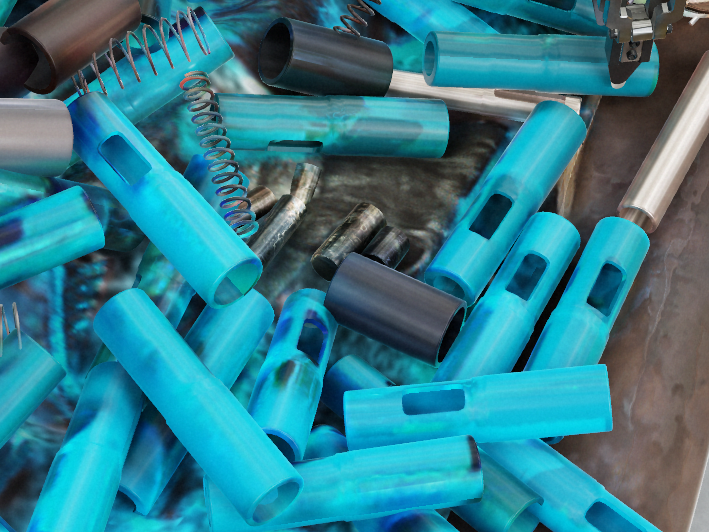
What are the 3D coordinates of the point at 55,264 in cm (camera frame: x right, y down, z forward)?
(-13.0, -0.1, 97.0)

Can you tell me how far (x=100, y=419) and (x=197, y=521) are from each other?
62 mm

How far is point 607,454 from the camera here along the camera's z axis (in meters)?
1.021

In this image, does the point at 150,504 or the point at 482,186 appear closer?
the point at 150,504

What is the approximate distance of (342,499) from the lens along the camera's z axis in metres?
0.938

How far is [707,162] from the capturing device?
111.5 cm

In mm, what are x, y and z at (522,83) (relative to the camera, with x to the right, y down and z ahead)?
(83, -91, 1103)

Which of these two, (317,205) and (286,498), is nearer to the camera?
(286,498)

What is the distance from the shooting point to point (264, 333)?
1.019m

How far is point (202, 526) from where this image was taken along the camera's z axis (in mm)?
957

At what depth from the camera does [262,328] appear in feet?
3.326

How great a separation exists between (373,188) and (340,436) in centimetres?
14.7

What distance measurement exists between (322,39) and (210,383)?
0.225m

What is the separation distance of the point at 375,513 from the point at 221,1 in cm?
32.9

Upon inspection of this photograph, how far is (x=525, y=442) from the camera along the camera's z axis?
99.0cm

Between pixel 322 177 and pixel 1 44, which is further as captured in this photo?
pixel 322 177

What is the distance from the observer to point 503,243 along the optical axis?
105.6 cm
